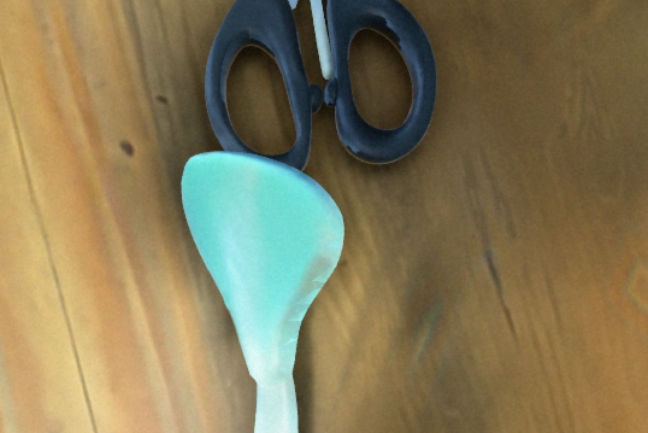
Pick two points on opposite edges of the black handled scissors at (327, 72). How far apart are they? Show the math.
True size ≈ 6.7 cm
Opposite edges: (205, 72), (436, 72)
Size in the image = 436 - 205 = 231 px
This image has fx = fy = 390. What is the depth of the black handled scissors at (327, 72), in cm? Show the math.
Distance from the camera = focal length × true size / size in the image = 390 × 6.7 / 231 = 11.3 cm
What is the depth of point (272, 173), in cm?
10.1
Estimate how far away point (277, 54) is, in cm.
11.6
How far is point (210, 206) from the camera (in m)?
0.102
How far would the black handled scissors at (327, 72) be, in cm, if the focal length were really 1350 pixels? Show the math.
Distance from the camera = focal length × true size / size in the image = 1350 × 6.7 / 231 = 39.2 cm
